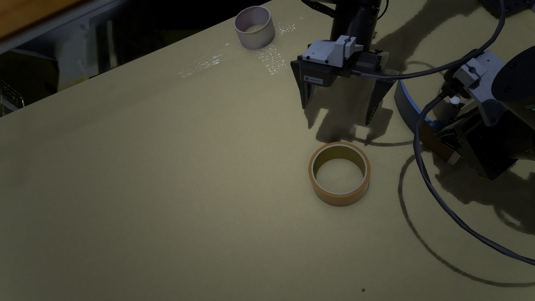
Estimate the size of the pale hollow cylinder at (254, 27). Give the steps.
Physical span ≈ 9.5 cm
Edge pixels: (248, 7), (261, 48)
Span in the image = √((261 - 248)² + (48 - 7)²) = 43 px
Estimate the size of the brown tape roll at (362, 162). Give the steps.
Physical span ≈ 10.1 cm
Edge pixels: (339, 141), (339, 206)
Span in the image = 206 - 141 = 65 px
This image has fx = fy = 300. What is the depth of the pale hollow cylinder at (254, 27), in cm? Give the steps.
Distance from the camera = focal length · physical span / span in the image = 300 · 9.5 / 43 = 66.3 cm
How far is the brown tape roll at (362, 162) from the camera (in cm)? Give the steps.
Distance from the camera = focal length · physical span / span in the image = 300 · 10.1 / 65 = 46.6 cm
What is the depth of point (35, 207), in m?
0.605
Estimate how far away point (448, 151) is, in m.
0.436
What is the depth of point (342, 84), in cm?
56.7
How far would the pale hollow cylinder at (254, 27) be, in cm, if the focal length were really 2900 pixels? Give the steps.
Distance from the camera = focal length · physical span / span in the image = 2900 · 9.5 / 43 = 640.7 cm
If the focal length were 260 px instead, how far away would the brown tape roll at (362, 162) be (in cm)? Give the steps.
Distance from the camera = focal length · physical span / span in the image = 260 · 10.1 / 65 = 40.4 cm
